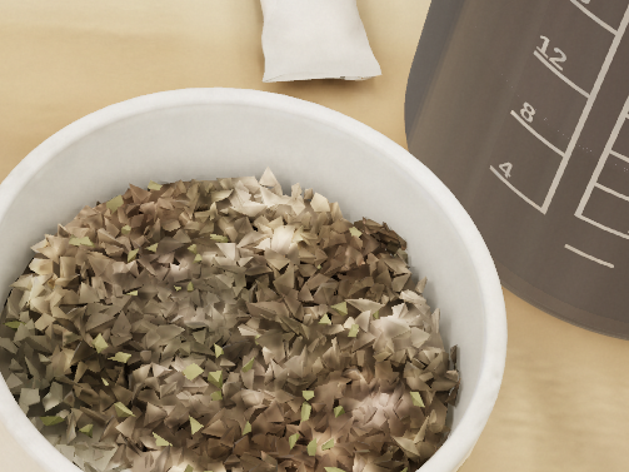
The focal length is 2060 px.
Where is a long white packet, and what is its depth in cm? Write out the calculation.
Pixel: (313, 20)
Opposite edges: (264, 22), (358, 15)
Size in the image = sqrt((358 - 264)**2 + (22 - 15)**2) = 94 px
Physical size ~ 1.9 cm
Distance = focal length * physical size / size in the image = 2060 * 1.9 / 94 = 41.6 cm
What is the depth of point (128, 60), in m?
0.399
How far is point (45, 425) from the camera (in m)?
0.300
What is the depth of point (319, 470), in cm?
30.2
